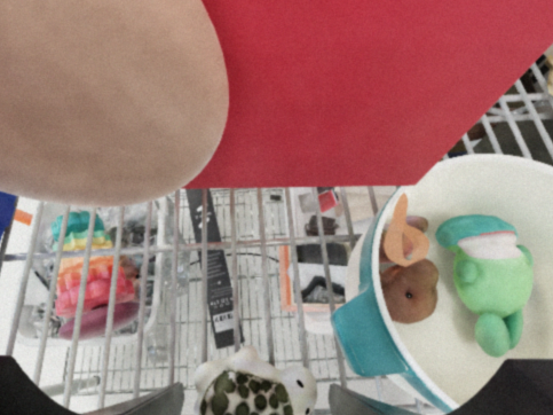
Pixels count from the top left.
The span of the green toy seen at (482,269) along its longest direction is 69 millimeters.
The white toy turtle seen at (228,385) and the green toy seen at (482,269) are 146 millimeters apart.
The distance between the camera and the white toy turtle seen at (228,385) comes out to 141 millimeters.
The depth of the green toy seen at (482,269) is 156 millimeters.
